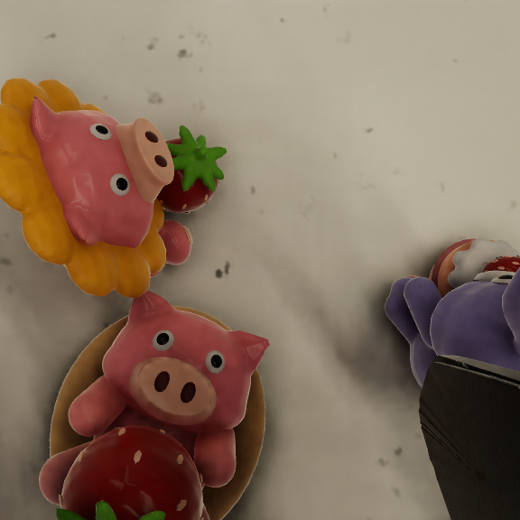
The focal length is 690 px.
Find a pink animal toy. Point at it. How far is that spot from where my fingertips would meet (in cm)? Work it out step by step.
Where the fingertips would meet: at (194, 341), depth ≈ 12.1 cm
Pink animal toy: at (137, 457), depth ≈ 13.9 cm
Forward = object depth - fingertip depth = 13.9 - 12.1 = 1.8 cm
Right of the fingertips ≈ -1.1 cm
Down from the fingertips ≈ 2.5 cm
Straight-line distance = sqrt(forward^2 + right^2 + down^2) = sqrt(1.8^2 + (-1.1)^2 + 2.5^2) = 3.3 cm
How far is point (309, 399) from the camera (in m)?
0.195
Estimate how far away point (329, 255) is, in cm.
20.4
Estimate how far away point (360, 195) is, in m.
0.208
